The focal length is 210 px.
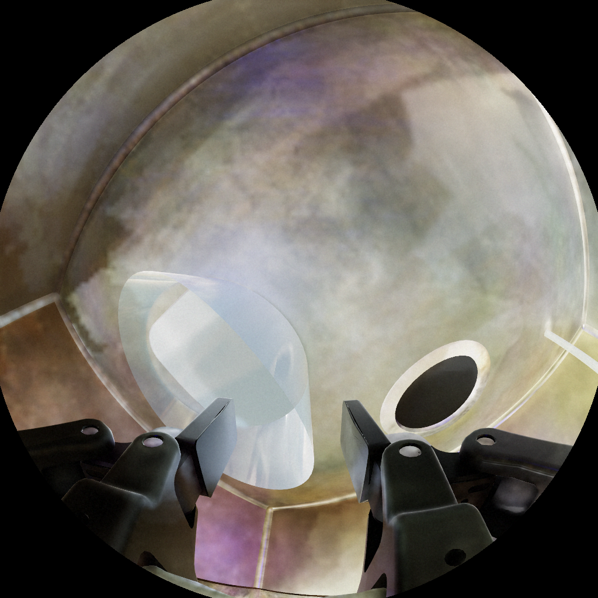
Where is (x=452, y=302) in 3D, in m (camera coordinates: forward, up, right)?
(0.108, -0.002, 0.093)

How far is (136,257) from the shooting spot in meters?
0.108

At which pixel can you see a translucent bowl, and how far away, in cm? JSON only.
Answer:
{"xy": [223, 339], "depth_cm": 12.1}

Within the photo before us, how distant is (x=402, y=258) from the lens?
0.102 metres

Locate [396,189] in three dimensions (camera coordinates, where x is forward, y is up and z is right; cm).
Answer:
(9.1, 5.5, 4.9)

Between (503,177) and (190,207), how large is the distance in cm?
19.7

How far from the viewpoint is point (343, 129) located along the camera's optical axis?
0.271 feet

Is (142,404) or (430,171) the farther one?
(142,404)

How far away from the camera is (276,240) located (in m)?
0.103

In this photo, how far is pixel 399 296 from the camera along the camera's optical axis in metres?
0.108

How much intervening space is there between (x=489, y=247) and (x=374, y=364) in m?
0.106

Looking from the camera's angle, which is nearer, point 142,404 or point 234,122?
point 234,122

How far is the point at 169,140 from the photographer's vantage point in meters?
0.085

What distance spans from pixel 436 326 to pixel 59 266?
1.012ft

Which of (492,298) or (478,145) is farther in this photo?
(492,298)

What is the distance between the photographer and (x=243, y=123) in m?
0.083

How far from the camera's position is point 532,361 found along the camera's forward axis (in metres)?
0.118

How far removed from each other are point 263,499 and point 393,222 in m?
0.341
